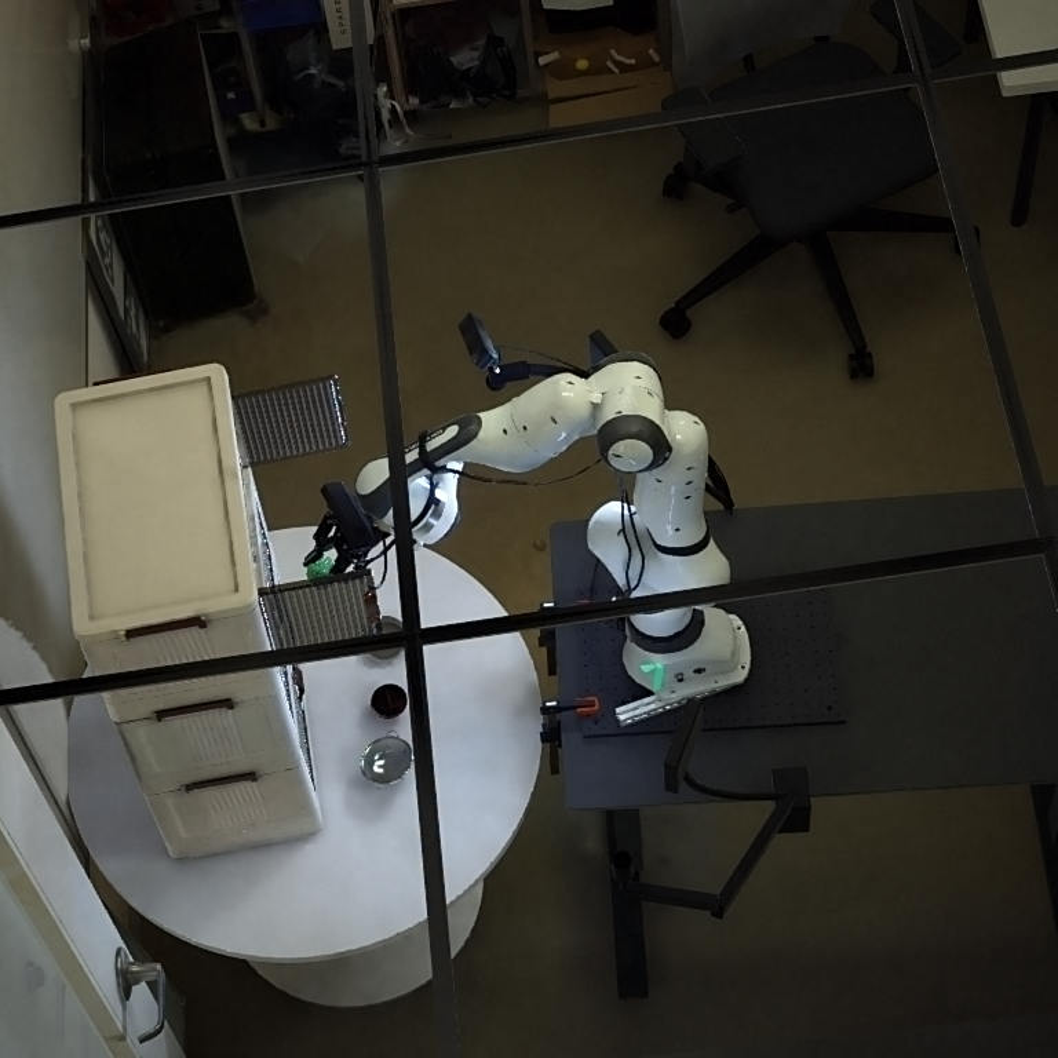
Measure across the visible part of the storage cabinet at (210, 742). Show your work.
Actual span ≈ 29.3 cm
Endpoints: (132, 769), (294, 714)
Span in the image = √((294 − 132)² + (769 − 714)²) = 171 px
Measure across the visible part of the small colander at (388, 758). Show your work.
Actual span ≈ 9.8 cm
Endpoints: (368, 779), (406, 742)
Span in the image = √((406 − 368)² + (779 − 742)²) = 53 px
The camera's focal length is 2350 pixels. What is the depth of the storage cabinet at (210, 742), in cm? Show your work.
Distance from the camera = focal length × actual span ÷ span in the image = 2350 × 29.3 ÷ 171 = 402.7 cm
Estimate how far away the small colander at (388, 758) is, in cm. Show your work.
Distance from the camera = focal length × actual span ÷ span in the image = 2350 × 9.8 ÷ 53 = 434.5 cm
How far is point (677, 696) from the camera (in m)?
4.119
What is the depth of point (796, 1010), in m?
4.774
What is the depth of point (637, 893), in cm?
372.9
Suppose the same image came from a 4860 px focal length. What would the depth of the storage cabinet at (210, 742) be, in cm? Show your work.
Distance from the camera = focal length × actual span ÷ span in the image = 4860 × 29.3 ÷ 171 = 832.7 cm
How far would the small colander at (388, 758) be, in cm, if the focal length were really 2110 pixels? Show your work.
Distance from the camera = focal length × actual span ÷ span in the image = 2110 × 9.8 ÷ 53 = 390.2 cm
